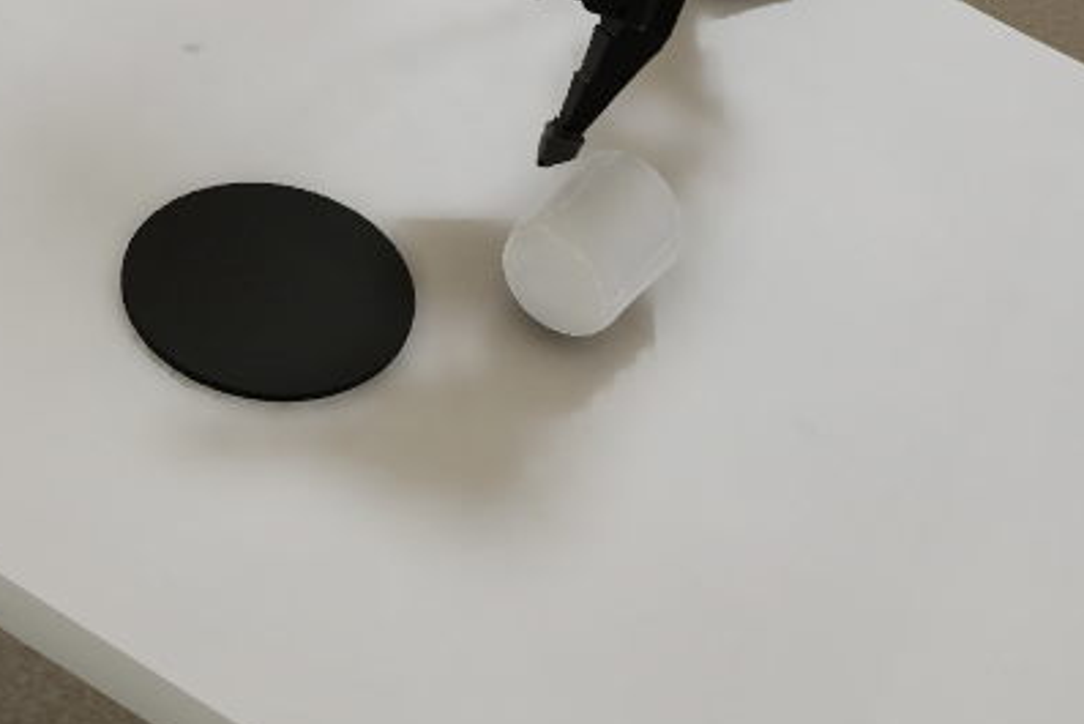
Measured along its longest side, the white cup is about 3.1 inches.
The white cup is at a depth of 30.6 inches.
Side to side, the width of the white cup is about 2.1 inches.
